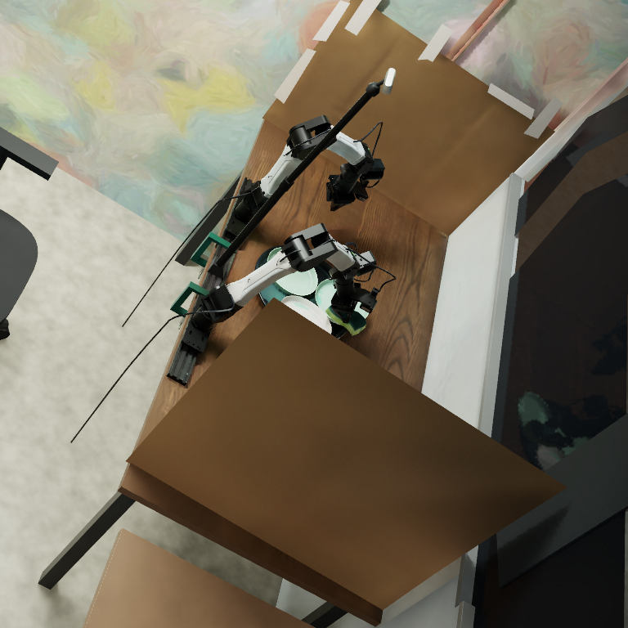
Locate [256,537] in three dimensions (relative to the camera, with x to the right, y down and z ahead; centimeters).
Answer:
(-15.3, 59.4, 319.0)

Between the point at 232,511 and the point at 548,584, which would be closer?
the point at 548,584

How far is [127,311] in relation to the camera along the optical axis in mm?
4389

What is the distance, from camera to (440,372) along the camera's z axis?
3.81m

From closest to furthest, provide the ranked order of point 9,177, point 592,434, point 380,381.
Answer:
point 380,381 < point 592,434 < point 9,177

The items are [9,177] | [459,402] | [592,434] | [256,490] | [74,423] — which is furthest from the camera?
[9,177]

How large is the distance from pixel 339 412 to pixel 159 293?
186.3cm

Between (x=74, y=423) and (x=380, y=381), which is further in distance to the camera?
(x=74, y=423)

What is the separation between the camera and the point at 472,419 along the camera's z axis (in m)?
3.42

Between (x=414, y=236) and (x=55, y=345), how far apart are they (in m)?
1.32

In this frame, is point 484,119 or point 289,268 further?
point 484,119

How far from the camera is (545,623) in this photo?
262.7 cm

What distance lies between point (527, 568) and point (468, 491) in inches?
8.82

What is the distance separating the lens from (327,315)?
3811mm

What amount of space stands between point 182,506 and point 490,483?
814 millimetres

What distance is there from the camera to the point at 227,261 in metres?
3.69

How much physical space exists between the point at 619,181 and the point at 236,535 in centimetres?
148.8

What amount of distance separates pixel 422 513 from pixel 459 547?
0.15m

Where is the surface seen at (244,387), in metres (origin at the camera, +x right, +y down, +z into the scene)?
(-0.164, 0.172, 2.822)

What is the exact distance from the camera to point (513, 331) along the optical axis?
3.58 m

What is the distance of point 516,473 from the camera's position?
278.4 cm

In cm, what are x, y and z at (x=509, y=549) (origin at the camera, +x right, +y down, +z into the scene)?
(47.4, 57.2, 292.0)

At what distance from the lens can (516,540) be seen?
291.2cm
